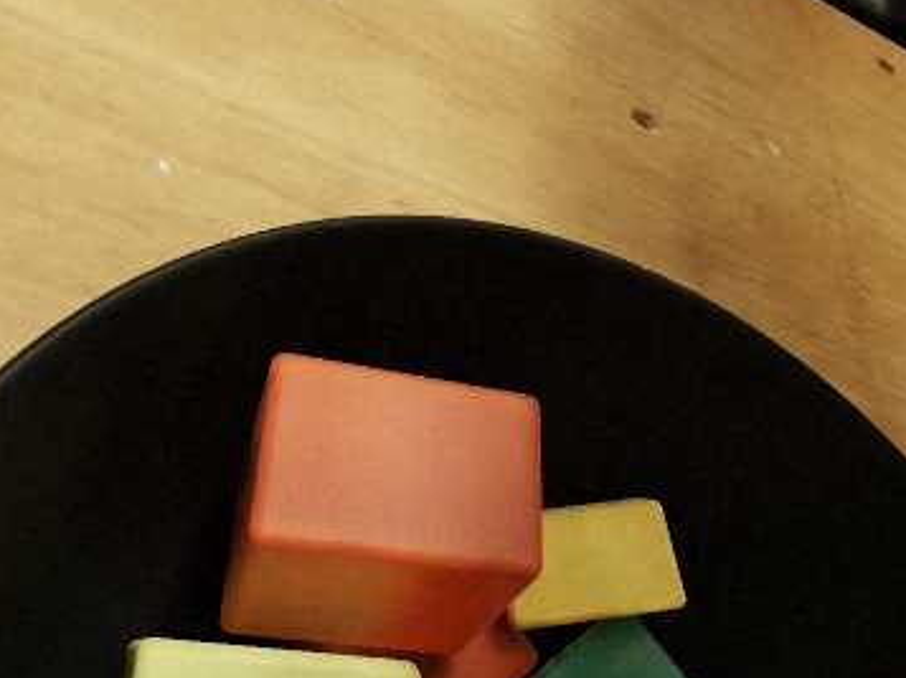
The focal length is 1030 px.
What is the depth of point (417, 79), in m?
0.283
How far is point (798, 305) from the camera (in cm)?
31.1
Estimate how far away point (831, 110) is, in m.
0.396
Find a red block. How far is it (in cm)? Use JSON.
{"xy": [389, 483], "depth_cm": 13.0}
